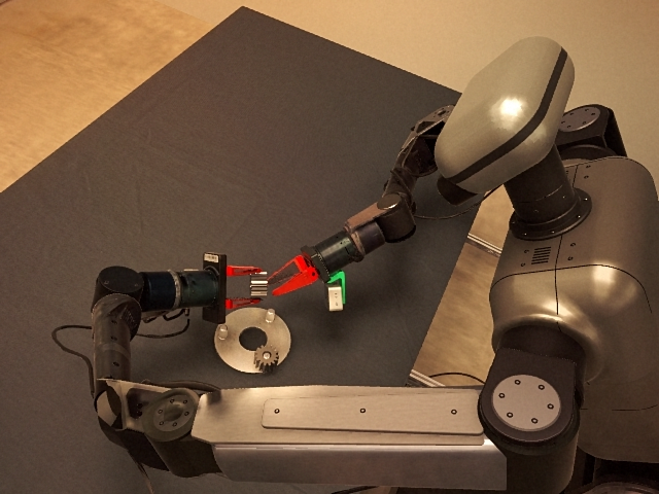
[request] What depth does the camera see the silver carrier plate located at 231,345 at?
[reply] 108.0 cm
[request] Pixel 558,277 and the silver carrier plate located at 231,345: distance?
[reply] 63.2 cm
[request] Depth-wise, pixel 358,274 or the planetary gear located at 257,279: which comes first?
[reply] the planetary gear located at 257,279
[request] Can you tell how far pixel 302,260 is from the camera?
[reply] 106.1 cm
